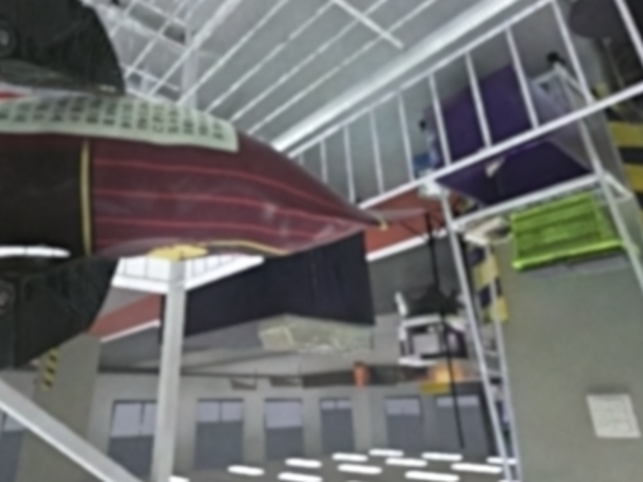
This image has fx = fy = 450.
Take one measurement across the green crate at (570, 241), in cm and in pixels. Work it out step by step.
Real size: about 26.9 cm
Edges: (555, 201), (576, 274)
Apparent size = sqrt((576 - 555)^2 + (274 - 201)^2) = 76 px
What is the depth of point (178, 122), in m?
0.165
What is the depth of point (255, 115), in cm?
184.4
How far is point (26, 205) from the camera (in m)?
0.140
